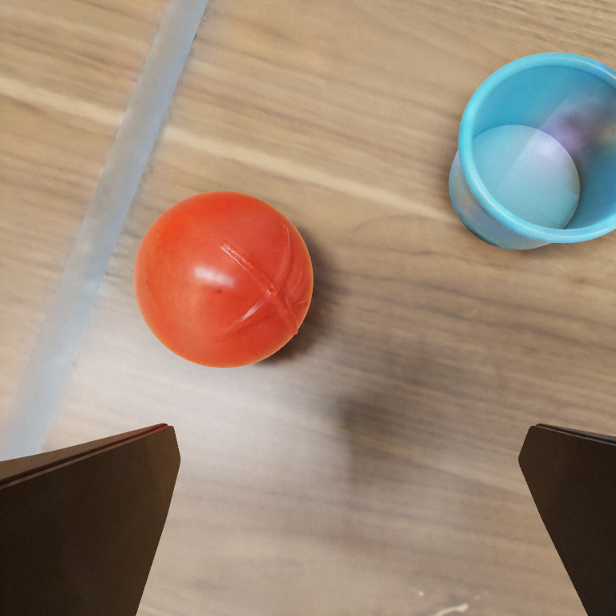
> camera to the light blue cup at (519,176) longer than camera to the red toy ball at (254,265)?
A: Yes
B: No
A
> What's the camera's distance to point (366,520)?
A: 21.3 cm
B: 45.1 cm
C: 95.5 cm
A
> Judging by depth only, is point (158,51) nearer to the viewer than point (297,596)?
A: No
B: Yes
A
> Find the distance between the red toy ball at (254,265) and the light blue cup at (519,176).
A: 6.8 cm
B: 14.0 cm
B
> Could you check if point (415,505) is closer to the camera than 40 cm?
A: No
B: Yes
B
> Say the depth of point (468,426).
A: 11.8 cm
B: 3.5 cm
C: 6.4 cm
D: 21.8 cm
D
